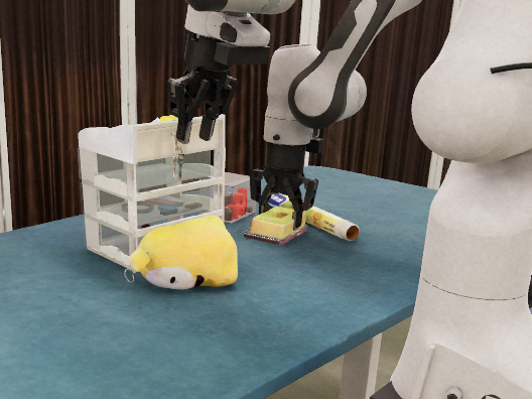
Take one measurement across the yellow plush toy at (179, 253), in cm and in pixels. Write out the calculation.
True size ≈ 10.4 cm
Edges: (178, 223), (182, 289)
Size in pixels = √((182 − 178)² + (289 − 223)²) = 66 px
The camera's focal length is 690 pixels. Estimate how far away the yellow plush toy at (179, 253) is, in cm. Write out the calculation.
Depth = focal length × true size ÷ size in pixels = 690 × 10.4 ÷ 66 = 108.7 cm
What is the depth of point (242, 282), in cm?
112.6
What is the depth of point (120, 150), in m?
1.11
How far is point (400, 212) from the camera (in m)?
1.57
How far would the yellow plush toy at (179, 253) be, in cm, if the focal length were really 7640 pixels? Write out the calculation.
Depth = focal length × true size ÷ size in pixels = 7640 × 10.4 ÷ 66 = 1203.9 cm
